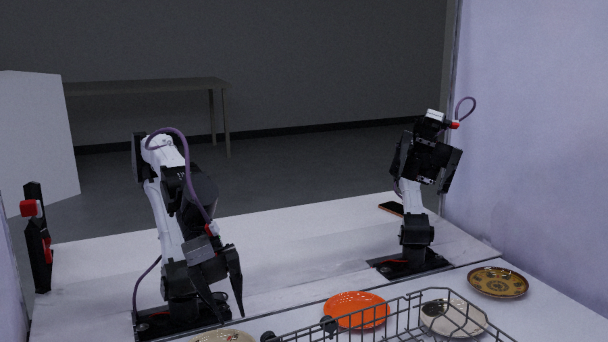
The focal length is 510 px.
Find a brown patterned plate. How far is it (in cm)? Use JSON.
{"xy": [513, 287], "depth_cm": 128.2}
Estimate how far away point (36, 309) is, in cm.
115.3
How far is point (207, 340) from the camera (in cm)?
105.0
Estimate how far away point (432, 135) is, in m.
1.181
